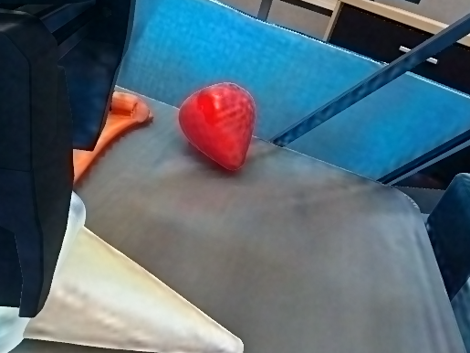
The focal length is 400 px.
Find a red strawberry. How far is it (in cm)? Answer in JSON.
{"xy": [224, 132], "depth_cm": 19.4}
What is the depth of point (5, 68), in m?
0.039
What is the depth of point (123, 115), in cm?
22.1
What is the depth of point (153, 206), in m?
0.164
